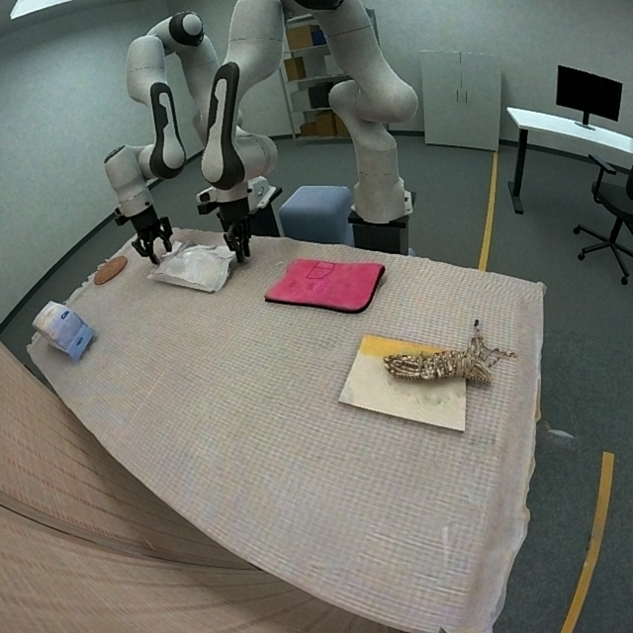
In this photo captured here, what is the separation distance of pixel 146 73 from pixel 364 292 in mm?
769

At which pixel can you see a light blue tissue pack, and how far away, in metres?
[74, 333], 0.701 metres

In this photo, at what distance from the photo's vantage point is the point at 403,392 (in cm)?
50.1

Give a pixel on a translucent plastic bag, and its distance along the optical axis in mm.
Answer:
(211,287), 782 mm

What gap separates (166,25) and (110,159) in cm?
40.1

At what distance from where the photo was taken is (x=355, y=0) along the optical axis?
0.434m

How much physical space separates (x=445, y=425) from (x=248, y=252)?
642 mm

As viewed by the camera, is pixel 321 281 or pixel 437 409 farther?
pixel 321 281

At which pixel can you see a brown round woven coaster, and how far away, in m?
(119,263), 1.014 m

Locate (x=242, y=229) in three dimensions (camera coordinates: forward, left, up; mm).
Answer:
(767, 184, 216)

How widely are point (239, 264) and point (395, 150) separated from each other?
51.0 cm

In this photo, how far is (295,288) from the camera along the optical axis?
0.724 meters

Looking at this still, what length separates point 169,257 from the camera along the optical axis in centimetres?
85.8

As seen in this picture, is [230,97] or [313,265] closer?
[230,97]

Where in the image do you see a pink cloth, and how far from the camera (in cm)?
(301,277), 74.7 cm

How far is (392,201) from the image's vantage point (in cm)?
81.8

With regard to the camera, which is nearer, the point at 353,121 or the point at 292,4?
the point at 292,4

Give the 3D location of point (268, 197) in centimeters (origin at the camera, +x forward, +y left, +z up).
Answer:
(108.7, 17.2, 42.7)

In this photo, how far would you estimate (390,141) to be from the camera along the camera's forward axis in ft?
2.345

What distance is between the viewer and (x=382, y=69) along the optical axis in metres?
0.553

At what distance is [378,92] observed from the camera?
1.897 feet
